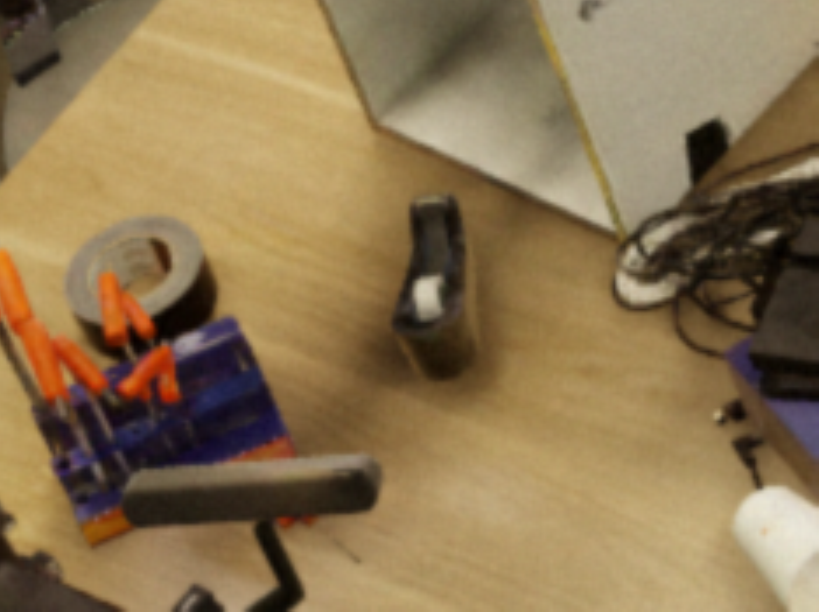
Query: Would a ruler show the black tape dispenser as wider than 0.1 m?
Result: no
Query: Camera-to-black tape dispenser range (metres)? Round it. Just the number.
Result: 3.5
